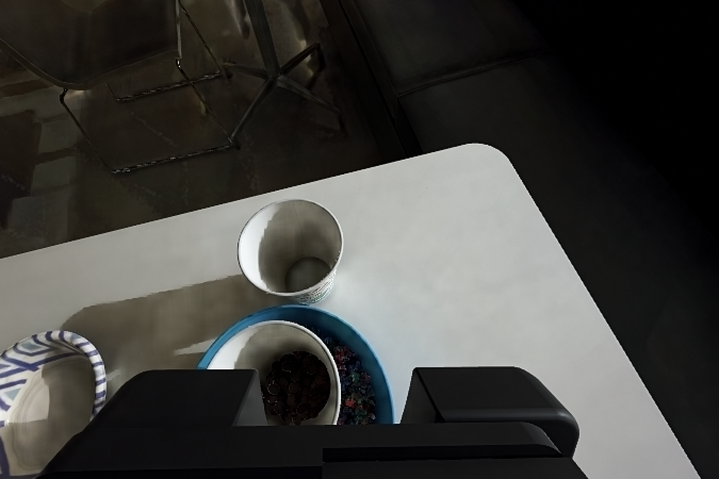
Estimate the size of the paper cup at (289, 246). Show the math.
True size ≈ 8.9 cm
Endpoints: (240, 232), (339, 262)
Size in pixels = √((339 - 240)² + (262 - 232)²) = 103 px
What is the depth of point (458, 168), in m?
0.401
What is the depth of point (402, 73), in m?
0.854
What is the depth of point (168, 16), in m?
1.097
